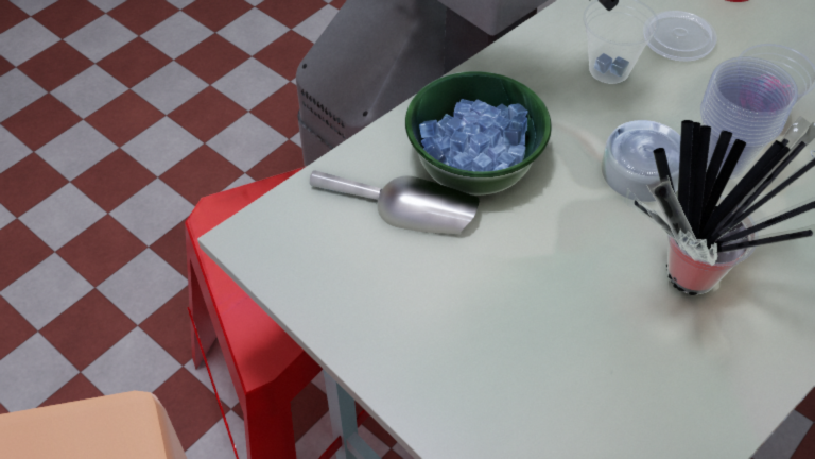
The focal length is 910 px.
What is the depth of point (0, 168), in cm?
212.1
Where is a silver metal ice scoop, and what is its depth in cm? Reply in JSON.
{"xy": [422, 197], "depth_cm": 106.1}
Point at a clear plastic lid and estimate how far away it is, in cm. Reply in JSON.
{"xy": [677, 24], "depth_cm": 128.1}
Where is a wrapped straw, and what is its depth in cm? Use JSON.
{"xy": [796, 134], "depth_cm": 93.4}
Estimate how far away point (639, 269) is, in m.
1.04
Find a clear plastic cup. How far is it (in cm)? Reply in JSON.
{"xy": [608, 61], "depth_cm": 118.1}
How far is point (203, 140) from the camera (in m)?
2.17
